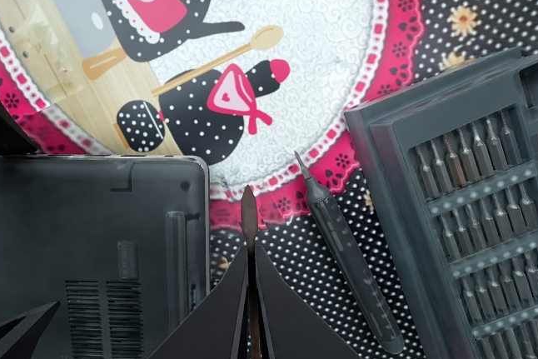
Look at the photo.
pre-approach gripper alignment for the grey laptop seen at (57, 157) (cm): 11 to the left, then 3 up
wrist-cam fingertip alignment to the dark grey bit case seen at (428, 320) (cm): 11 to the right, then 6 down
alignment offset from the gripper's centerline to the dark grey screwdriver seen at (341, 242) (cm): 6 to the right, then 2 down
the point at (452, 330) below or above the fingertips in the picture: below
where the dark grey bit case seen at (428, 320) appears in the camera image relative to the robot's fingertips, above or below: below
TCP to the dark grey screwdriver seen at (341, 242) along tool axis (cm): 3
